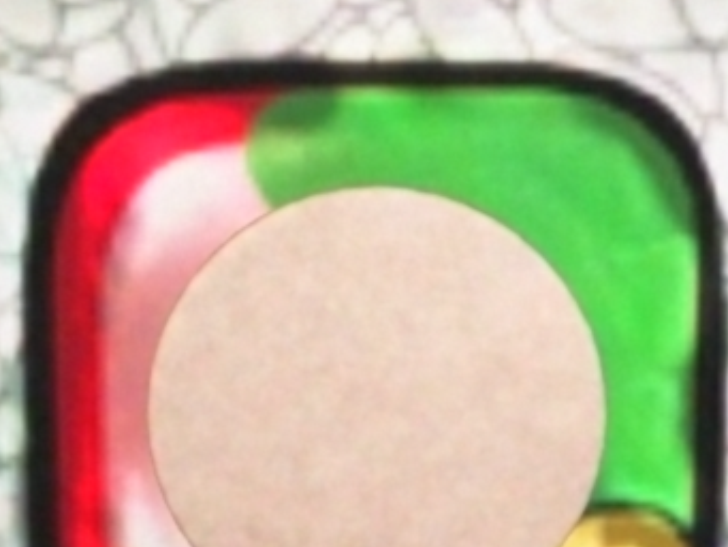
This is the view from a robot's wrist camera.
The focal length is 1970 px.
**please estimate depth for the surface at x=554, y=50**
approximately 6.6 centimeters

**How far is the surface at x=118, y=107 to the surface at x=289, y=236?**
approximately 0.7 centimeters

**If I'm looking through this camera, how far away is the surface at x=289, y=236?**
approximately 6.7 centimeters

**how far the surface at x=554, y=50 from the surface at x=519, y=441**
approximately 1.3 centimeters

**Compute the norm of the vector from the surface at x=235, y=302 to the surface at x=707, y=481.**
approximately 1.7 centimeters

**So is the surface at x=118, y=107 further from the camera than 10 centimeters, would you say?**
no

